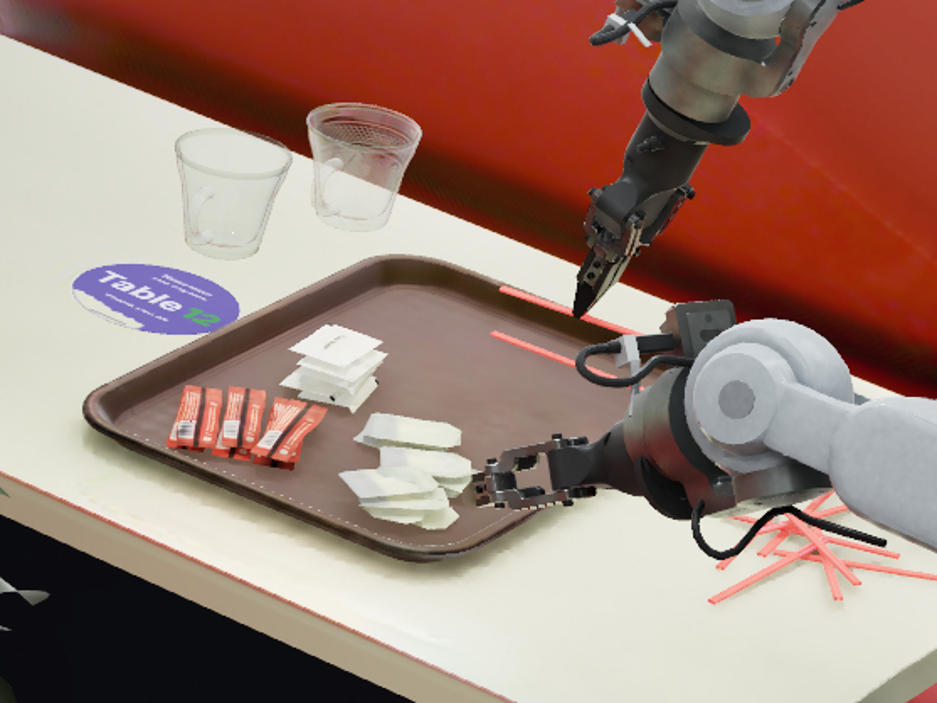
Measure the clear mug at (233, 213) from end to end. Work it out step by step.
Physical size ≈ 10.1 cm
Edge pixels: (233, 129), (233, 260)
Size in the image = 260 - 129 = 131 px
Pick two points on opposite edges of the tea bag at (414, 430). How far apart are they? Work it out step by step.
Physical size ≈ 6.0 cm
Edge pixels: (372, 425), (460, 436)
Size in the image = sqrt((460 - 372)^2 + (436 - 425)^2) = 89 px
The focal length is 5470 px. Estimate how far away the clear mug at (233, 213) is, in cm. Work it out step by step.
Distance from the camera = focal length * physical size / size in the image = 5470 * 10.1 / 131 = 421.7 cm
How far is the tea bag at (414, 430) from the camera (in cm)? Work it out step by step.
Distance from the camera = focal length * physical size / size in the image = 5470 * 6.0 / 89 = 368.8 cm
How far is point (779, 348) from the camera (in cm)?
311.3
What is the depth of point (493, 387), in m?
3.833
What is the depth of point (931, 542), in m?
3.051
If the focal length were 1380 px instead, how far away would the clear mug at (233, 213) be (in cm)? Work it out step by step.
Distance from the camera = focal length * physical size / size in the image = 1380 * 10.1 / 131 = 106.4 cm
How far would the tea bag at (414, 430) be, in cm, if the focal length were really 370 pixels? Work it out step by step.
Distance from the camera = focal length * physical size / size in the image = 370 * 6.0 / 89 = 24.9 cm
